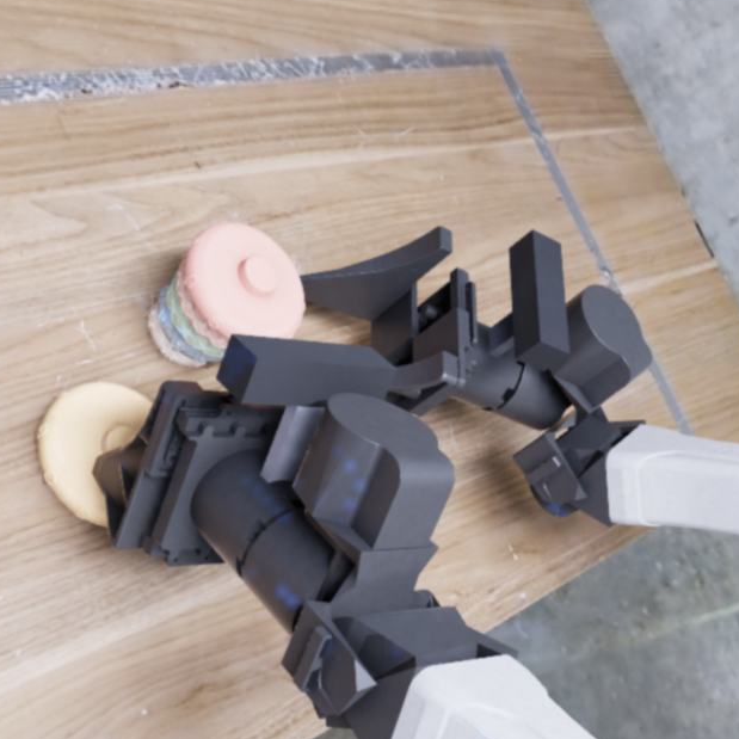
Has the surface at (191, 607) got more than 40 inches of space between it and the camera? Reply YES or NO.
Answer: NO
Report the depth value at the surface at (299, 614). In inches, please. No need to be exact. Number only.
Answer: 24
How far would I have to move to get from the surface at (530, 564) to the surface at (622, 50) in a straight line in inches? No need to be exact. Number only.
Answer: 28
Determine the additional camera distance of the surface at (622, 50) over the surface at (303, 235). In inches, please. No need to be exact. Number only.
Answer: 18
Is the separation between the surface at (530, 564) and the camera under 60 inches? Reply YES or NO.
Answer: YES
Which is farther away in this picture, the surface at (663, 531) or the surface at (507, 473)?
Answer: surface at (663, 531)
